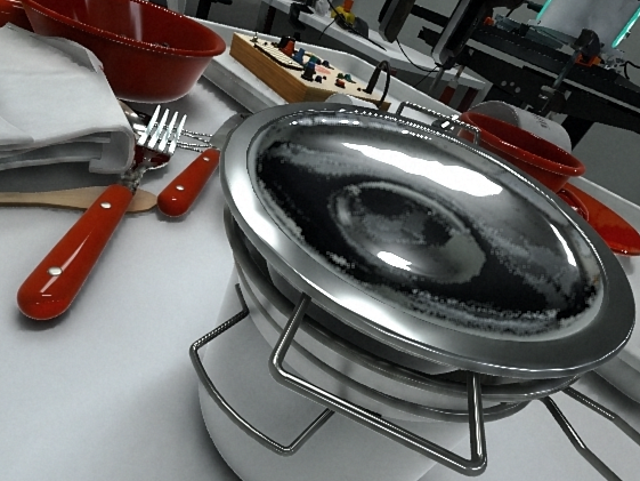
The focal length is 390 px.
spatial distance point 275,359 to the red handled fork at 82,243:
14.1 cm.
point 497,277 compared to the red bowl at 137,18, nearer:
Point 497,277.
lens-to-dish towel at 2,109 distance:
19.6 cm.
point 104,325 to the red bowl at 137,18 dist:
35.6 cm.
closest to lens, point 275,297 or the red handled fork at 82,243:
Point 275,297.
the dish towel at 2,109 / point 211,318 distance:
16.0 cm.
